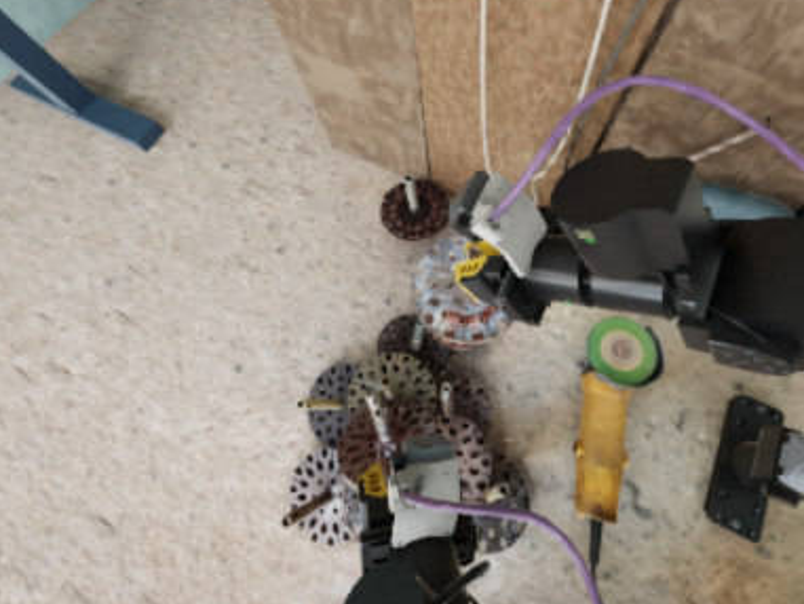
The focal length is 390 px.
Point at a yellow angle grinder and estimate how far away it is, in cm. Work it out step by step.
Pixel: (600, 482)
Edges: (597, 521), (631, 321)
Size in the image = sqrt((631 - 597)^2 + (521 - 321)^2) = 203 px
Actual size: about 29.2 cm
Depth = focal length * actual size / size in the image = 390 * 29.2 / 203 = 56.1 cm
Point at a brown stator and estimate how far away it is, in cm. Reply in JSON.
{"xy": [444, 391], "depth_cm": 55.5}
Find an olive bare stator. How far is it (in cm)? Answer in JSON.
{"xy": [395, 379], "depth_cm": 62.5}
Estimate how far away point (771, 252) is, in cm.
21.6
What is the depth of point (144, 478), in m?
0.66
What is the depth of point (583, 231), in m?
0.22
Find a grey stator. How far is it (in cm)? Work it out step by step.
Pixel: (467, 315)
Edges: (432, 245), (476, 344)
Size in the image = sqrt((476 - 432)^2 + (344 - 245)^2) = 108 px
Actual size: about 13.8 cm
Depth = focal length * actual size / size in the image = 390 * 13.8 / 108 = 49.8 cm
